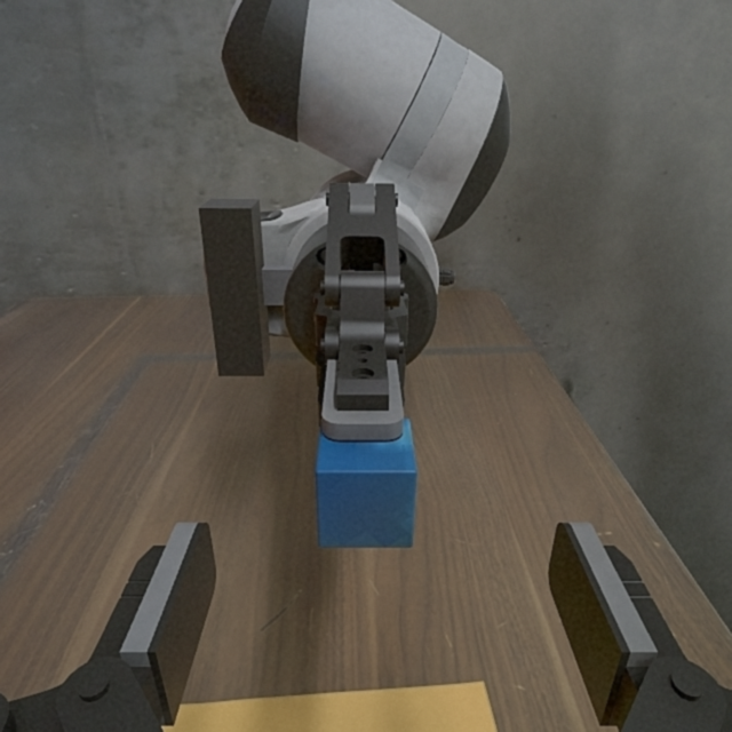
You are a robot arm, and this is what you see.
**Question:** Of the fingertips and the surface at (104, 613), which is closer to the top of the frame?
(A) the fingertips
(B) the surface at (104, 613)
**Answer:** (A)

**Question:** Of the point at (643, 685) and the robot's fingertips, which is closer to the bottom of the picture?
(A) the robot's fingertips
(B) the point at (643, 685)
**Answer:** (B)

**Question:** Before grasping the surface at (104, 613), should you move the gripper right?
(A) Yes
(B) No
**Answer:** (B)

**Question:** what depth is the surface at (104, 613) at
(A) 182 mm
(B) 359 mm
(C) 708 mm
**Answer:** (B)

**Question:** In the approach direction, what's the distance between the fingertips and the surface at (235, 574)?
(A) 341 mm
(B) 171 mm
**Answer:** (B)

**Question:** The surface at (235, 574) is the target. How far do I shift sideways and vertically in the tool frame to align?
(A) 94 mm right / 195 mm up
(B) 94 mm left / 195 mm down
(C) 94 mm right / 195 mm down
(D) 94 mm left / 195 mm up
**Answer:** (B)

